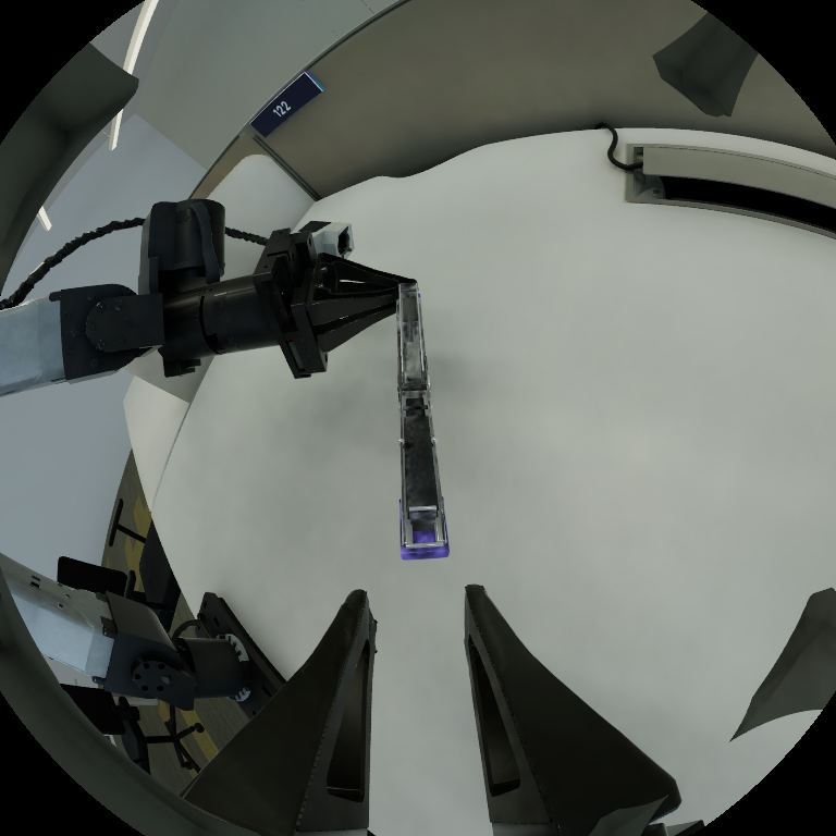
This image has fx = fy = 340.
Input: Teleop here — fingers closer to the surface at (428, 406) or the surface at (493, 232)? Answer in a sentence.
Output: Closest is the surface at (428, 406).
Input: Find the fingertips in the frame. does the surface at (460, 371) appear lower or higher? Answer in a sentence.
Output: In the frame, the surface at (460, 371) appears higher than the fingertips.
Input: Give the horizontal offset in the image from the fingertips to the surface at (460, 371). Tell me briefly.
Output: 4.1 centimeters to the right, approximately.
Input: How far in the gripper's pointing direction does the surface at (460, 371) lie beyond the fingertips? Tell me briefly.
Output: Around 19.8 centimeters forward.
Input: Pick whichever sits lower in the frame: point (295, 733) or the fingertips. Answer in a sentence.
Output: In the frame, point (295, 733) appears lower than the fingertips.
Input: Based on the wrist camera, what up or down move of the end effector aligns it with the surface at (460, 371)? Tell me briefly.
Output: Roughly 1.1 centimeters up.
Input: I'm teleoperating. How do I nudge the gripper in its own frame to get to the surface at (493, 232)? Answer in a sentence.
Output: You'd move 8.8 centimeters to the right, 13.4 centimeters up and 30.1 centimeters forward.
